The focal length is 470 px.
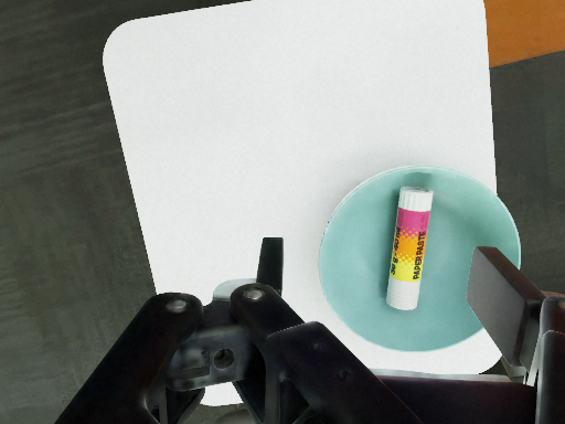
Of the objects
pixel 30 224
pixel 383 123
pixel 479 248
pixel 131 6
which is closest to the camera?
pixel 479 248

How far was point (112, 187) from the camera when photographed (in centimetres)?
114.0

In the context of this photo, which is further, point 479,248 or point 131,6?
point 131,6

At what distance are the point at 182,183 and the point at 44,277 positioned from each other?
3.037ft

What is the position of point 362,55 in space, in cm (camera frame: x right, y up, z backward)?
(7.4, 14.5, -43.1)

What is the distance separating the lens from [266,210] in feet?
1.56

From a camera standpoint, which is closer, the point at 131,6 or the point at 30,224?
the point at 131,6

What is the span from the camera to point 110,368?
90 mm

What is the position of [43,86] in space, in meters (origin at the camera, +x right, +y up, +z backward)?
(-0.562, 0.296, -1.089)

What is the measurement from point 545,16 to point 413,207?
808 millimetres

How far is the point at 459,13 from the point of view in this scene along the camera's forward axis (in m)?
0.42

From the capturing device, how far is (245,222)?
48.0 centimetres

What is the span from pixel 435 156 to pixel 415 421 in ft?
1.32

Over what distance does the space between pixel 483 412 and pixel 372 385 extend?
22 millimetres

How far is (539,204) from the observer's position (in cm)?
107.6

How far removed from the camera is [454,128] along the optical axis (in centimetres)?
44.1

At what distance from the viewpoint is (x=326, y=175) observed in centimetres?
46.1

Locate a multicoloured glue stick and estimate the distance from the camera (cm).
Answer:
[408,226], 43.0 cm
